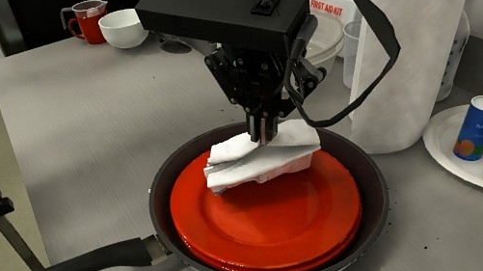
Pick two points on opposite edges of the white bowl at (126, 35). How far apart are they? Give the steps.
Actual size ≈ 12.2 cm
Edge pixels: (111, 12), (136, 48)
Size in pixels = √((136 - 111)² + (48 - 12)²) = 44 px
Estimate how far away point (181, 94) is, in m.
0.86
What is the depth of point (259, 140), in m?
0.45
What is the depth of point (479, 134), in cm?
57.3
